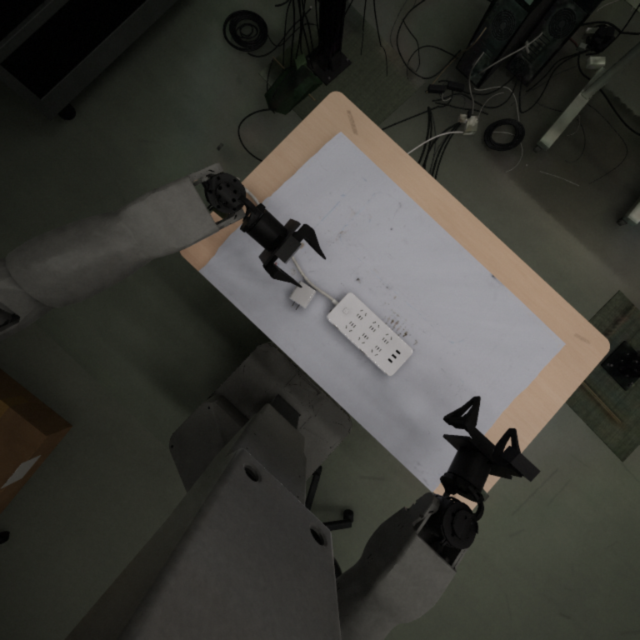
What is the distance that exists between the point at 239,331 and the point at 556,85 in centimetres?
205.5

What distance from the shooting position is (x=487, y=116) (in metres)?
1.440

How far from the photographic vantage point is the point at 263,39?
55.60 inches

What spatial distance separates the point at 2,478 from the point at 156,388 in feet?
2.159

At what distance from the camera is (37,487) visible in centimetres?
130.0

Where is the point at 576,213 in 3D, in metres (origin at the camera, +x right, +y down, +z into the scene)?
(1.304, -0.541, 1.431)

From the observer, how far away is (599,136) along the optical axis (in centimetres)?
145.3

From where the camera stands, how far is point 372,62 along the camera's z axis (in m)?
1.430

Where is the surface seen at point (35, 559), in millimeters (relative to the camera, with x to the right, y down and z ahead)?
(-1302, 1096, 1287)

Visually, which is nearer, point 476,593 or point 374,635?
point 374,635

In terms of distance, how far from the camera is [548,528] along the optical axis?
1.359 metres

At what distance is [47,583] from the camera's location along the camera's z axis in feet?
4.212

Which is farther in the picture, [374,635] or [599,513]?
[599,513]

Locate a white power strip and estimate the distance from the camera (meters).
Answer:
[351, 307], 0.674 meters

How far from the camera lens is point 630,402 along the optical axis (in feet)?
4.569

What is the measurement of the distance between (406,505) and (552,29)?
7.314ft

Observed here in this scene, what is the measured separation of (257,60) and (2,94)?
4.111 feet

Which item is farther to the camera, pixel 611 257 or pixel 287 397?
pixel 611 257
